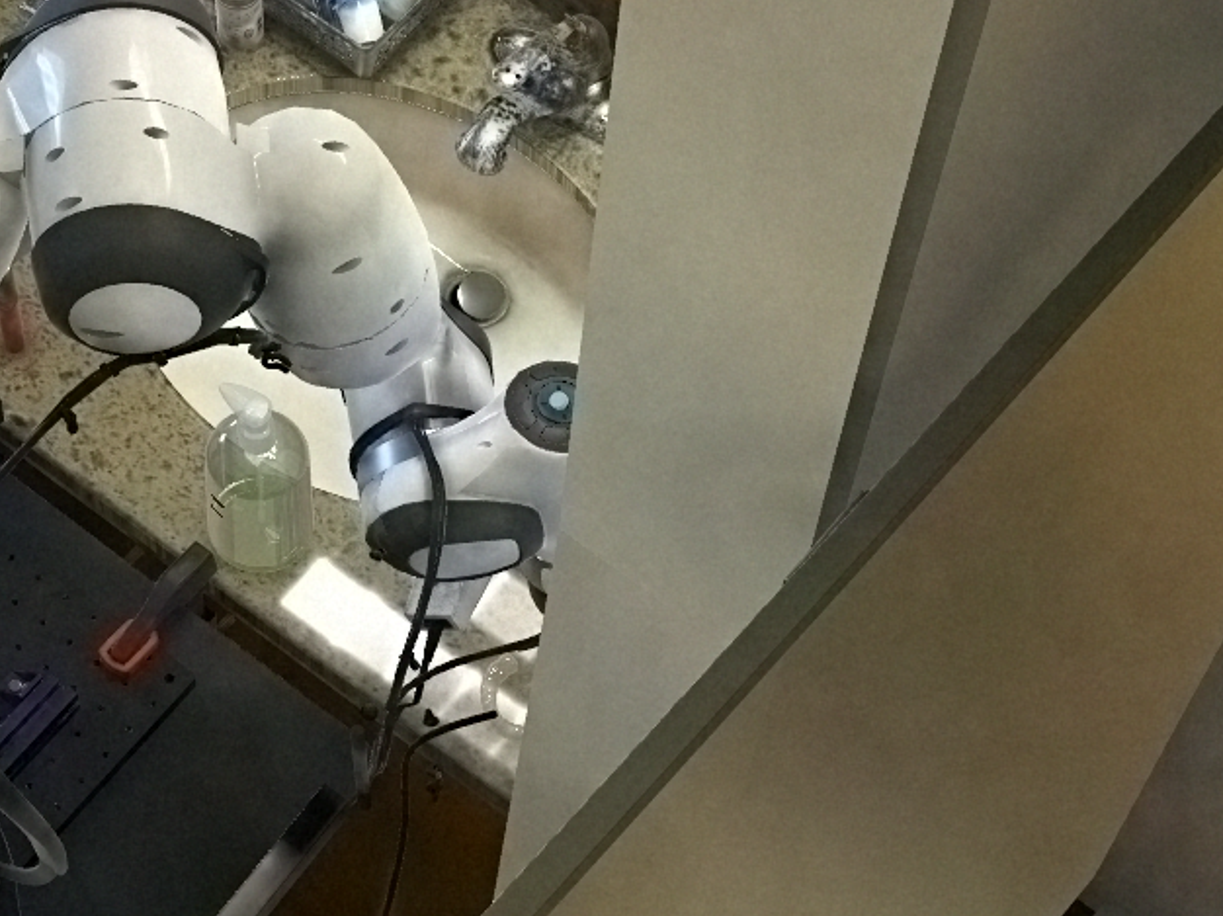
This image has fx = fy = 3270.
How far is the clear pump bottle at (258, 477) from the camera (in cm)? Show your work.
Physical size ≈ 7.3 cm
Edges: (205, 477), (310, 477)
Size in pixels = 310 − 205 = 105 px
Distance = focal length × physical size / size in pixels = 3270 × 7.3 / 105 = 227.3 cm
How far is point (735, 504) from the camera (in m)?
1.369
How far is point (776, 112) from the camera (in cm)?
112.7
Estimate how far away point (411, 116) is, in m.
2.586
